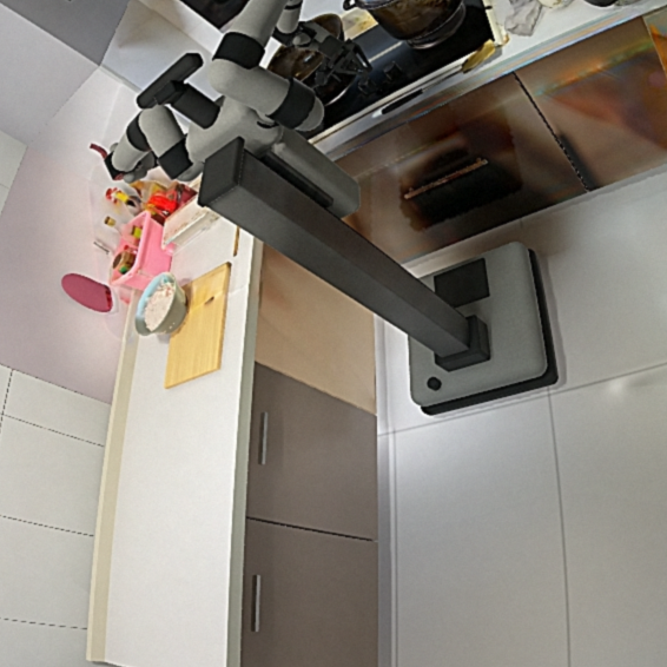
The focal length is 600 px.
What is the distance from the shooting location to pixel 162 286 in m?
1.872

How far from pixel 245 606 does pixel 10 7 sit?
1.792m

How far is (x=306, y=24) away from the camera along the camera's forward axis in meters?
1.378

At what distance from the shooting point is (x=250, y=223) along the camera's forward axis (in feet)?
3.993

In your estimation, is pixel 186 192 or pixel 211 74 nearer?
pixel 211 74

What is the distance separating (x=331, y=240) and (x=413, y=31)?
712mm

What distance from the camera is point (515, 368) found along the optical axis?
1.718 meters

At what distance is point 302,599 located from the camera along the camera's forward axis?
1558 millimetres

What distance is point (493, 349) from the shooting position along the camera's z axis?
1.788 m

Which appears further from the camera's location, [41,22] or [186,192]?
[186,192]

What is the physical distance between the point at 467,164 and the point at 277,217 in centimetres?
85.7

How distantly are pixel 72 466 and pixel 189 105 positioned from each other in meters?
1.194

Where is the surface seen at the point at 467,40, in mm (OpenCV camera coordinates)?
(369, -815, 1495)

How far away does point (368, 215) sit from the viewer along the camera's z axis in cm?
204.8

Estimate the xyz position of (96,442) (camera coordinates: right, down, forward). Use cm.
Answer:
(-77.8, 35.2, 182.4)

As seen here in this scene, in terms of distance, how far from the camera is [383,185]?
75.08 inches

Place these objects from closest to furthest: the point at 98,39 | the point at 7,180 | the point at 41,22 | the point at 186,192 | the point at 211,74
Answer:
1. the point at 211,74
2. the point at 41,22
3. the point at 98,39
4. the point at 7,180
5. the point at 186,192

